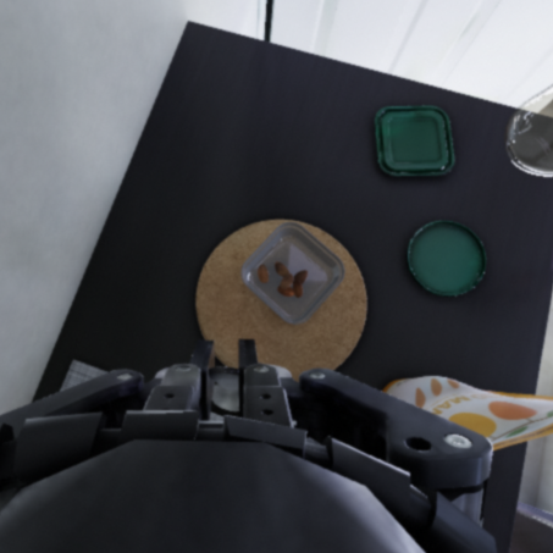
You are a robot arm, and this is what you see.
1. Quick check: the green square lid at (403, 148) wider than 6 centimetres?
Yes.
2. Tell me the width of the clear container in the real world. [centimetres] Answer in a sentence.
The estimated width of the clear container is 8.7 centimetres.
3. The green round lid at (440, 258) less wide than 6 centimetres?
No.
